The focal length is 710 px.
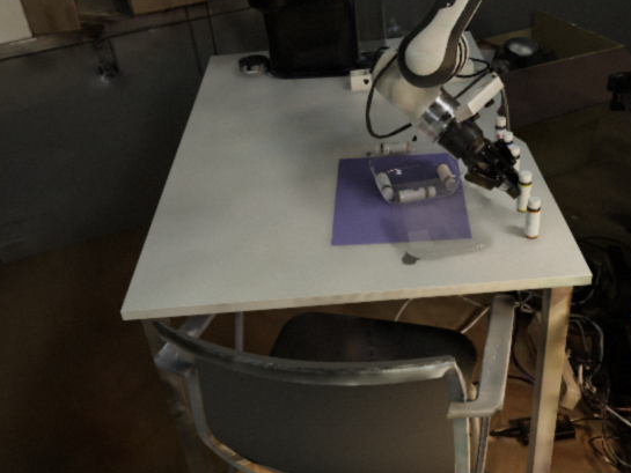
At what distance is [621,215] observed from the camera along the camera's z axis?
2.568m

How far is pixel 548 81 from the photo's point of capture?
241.8 cm

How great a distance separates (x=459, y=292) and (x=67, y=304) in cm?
170.0

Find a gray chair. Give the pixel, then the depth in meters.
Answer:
(372, 400), 1.085 meters

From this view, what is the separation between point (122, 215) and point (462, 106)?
1895 mm

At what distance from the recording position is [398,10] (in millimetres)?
2767

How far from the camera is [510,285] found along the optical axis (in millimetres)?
1190

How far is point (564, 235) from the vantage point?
127.2 cm

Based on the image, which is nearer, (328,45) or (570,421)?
(570,421)

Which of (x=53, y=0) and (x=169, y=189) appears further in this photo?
(x=53, y=0)

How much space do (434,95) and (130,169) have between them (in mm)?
1709

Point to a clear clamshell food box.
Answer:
(420, 220)

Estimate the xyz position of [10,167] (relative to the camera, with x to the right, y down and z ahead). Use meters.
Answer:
(-1.091, -0.249, 2.566)

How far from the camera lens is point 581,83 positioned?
7.935 ft

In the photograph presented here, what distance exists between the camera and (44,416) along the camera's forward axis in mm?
2060

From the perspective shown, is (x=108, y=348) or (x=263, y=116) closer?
(x=263, y=116)

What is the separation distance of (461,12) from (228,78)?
3.389 feet

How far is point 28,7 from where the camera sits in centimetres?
232.1

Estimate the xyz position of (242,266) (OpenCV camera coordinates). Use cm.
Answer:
(-13.3, 5.5, 129.8)
